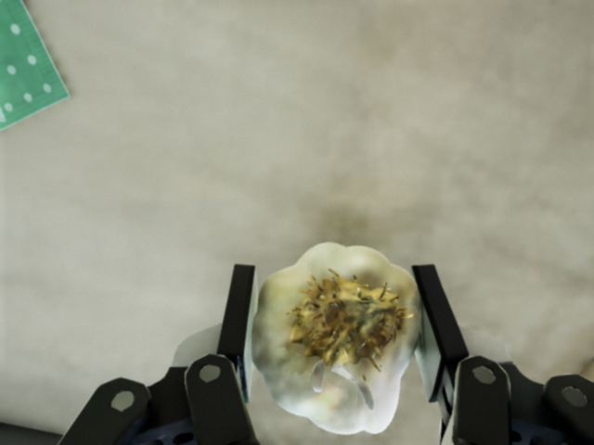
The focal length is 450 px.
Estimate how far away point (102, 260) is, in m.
0.18
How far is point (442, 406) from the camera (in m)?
0.12
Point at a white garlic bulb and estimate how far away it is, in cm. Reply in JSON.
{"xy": [318, 332], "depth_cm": 11.5}
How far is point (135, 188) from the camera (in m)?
0.17
